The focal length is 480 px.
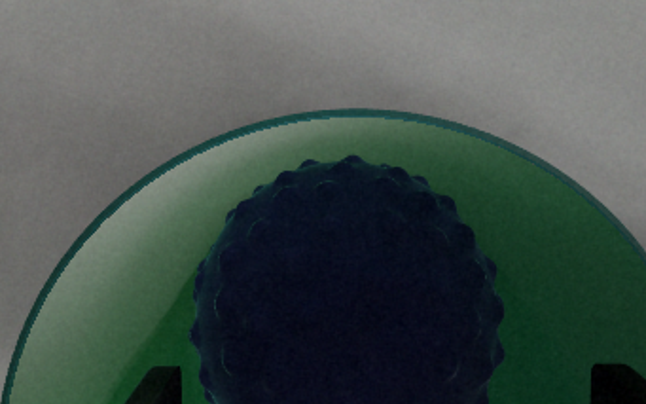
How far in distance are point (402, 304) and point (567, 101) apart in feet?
0.398

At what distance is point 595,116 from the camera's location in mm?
179

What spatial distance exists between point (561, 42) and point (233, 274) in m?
0.147

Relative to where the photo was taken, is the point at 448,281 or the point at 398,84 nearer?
the point at 448,281

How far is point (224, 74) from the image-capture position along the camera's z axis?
0.175 meters

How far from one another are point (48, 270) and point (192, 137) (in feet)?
0.246

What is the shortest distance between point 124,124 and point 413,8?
0.117 meters

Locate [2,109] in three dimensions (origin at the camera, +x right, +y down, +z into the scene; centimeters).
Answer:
(-12.0, -3.6, 17.7)

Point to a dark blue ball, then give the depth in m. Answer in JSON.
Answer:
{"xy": [353, 363], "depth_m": 0.101}

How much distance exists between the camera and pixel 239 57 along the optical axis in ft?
0.572

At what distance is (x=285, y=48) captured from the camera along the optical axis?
0.174 m

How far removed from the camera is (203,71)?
17.5 cm

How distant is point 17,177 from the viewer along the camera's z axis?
0.182 m

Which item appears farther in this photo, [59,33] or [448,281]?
[59,33]

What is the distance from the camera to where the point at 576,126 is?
7.07 inches

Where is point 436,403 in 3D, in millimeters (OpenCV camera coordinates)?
(24, 41, 108)

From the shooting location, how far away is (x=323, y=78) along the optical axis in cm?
17.6
